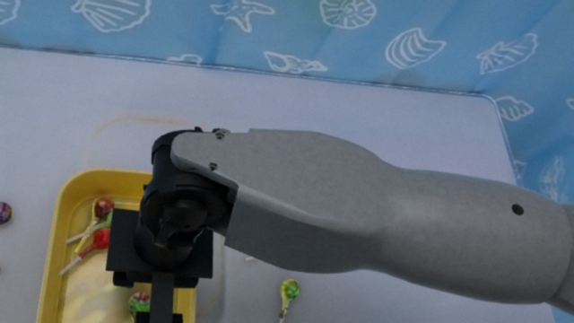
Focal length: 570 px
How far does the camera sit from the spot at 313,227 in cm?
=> 43.2 cm.
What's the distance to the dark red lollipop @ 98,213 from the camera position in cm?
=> 71.0 cm.
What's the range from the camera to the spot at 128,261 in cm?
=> 54.6 cm.
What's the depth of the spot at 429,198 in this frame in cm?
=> 45.8 cm.
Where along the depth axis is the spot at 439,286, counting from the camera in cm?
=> 47.6 cm.
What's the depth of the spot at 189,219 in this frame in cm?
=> 45.8 cm.
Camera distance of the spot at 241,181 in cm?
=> 43.3 cm.
